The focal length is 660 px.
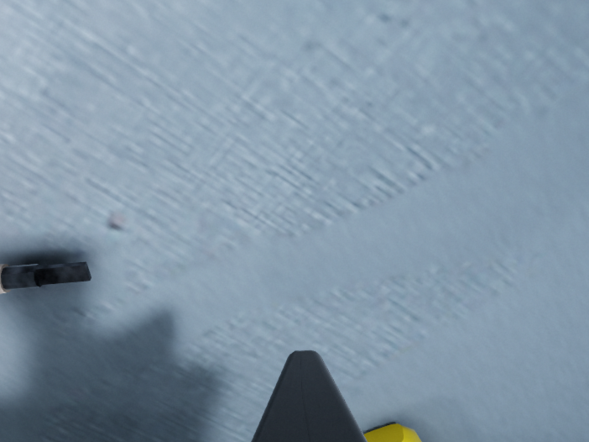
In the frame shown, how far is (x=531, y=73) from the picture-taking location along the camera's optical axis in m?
0.202

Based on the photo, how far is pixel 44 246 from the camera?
237mm

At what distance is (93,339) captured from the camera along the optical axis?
0.261 meters

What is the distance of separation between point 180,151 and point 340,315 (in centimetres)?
8.9

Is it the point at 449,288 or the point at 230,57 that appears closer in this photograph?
the point at 230,57

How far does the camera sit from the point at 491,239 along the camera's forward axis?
236 mm

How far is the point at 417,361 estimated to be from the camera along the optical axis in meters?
0.268

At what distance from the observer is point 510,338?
0.261m

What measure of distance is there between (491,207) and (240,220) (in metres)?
0.087

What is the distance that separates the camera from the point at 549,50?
199 millimetres

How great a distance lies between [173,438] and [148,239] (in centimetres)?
10.7

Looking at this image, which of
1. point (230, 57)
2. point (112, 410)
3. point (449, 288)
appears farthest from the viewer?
point (112, 410)

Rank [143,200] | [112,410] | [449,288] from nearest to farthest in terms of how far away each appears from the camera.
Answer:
[143,200] → [449,288] → [112,410]

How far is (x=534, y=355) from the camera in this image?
266 mm

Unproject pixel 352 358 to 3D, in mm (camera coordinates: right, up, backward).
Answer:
(23, -55, -267)

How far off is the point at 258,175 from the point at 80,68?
6.5 cm

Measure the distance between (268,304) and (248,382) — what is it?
0.140 feet

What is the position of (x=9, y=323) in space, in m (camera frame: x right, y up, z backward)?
(-0.111, -0.040, -0.257)

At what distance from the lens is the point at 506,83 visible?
0.670 ft

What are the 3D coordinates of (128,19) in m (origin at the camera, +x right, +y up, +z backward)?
(-0.049, 0.059, -0.193)

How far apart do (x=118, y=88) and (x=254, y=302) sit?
94 mm

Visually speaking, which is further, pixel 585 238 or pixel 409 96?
pixel 585 238

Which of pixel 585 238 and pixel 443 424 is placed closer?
pixel 585 238
